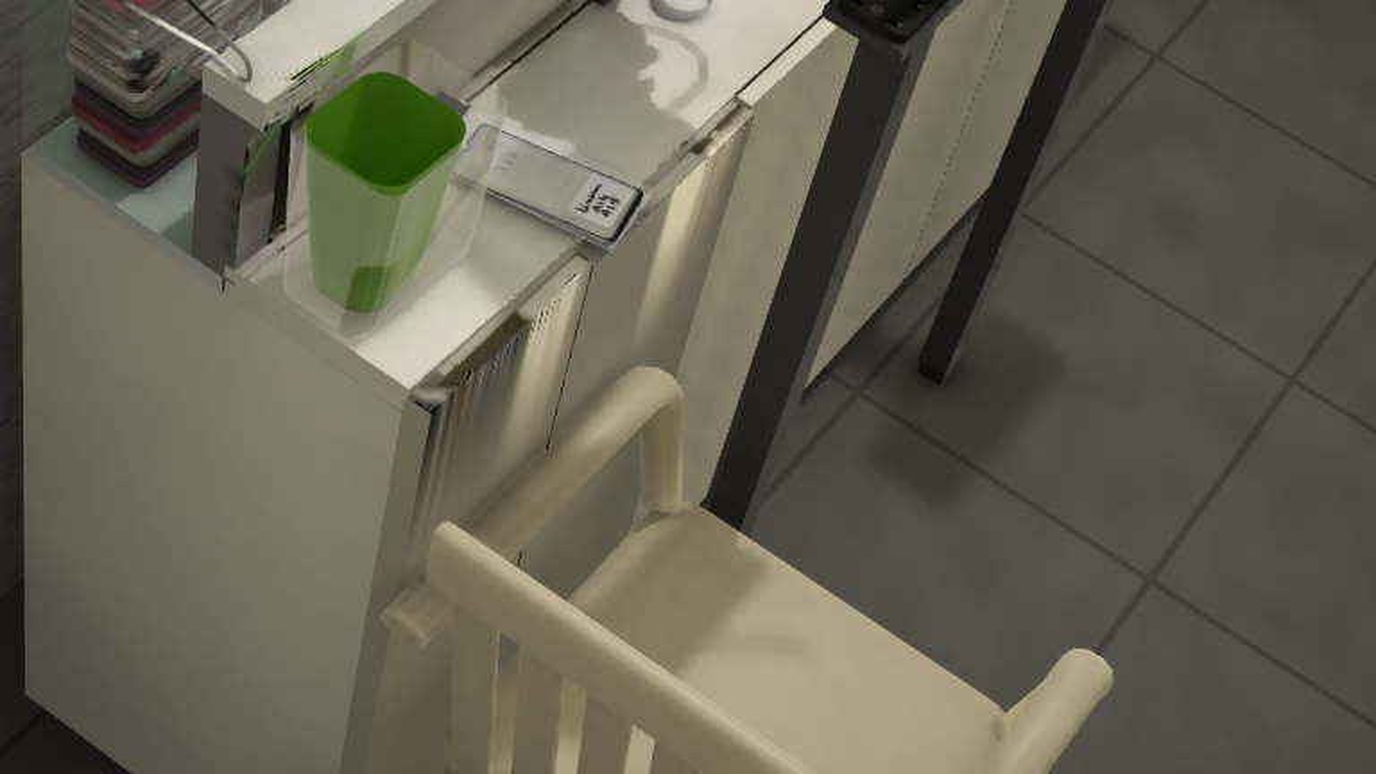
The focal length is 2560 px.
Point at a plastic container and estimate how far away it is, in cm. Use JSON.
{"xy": [334, 221], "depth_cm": 199.7}
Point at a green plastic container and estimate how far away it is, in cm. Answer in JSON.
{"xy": [396, 138], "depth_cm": 208.0}
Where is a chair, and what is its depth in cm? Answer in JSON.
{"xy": [667, 617], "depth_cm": 255.2}
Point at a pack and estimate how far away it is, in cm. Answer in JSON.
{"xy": [538, 165], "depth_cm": 225.2}
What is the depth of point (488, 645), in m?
2.112
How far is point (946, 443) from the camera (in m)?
3.344
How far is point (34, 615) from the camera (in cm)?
271.3
